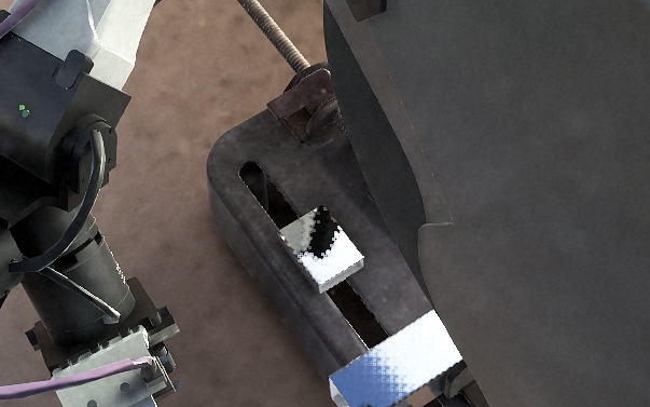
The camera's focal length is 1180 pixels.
Which one is more distant from the lens: the spot at pixel (440, 358) or the spot at pixel (486, 164)? Answer: The spot at pixel (440, 358)
Which one is more distant from the lens: the spot at pixel (354, 304) or the spot at pixel (54, 358)? Answer: The spot at pixel (354, 304)
Which one is more distant from the lens: the spot at pixel (376, 308) or the spot at pixel (241, 98)? Answer: The spot at pixel (241, 98)
Please estimate how far the spot at pixel (486, 164) lies from the spot at pixel (376, 308). Answer: 17.1 in
How far is the small offcut at (319, 241) from me, looking through this camera? Answer: 31.3 in
I need to know if the spot at pixel (54, 292) is closer than 10 in to the camera. (yes/no) Answer: No
